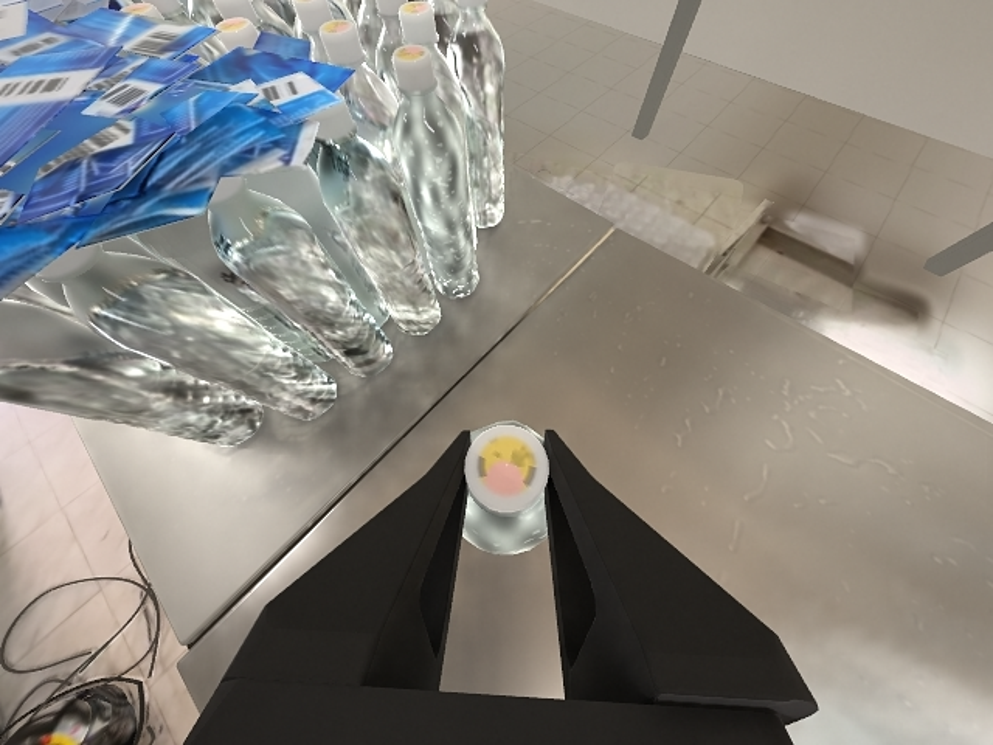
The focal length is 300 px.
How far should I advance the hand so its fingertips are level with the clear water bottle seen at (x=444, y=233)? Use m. Roughly 0.263 m.
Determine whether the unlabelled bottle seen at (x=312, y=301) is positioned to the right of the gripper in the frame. No
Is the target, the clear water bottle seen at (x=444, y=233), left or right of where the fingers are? Should be left.
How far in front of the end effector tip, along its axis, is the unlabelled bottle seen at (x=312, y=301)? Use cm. The unlabelled bottle seen at (x=312, y=301) is 14.4 cm ahead.
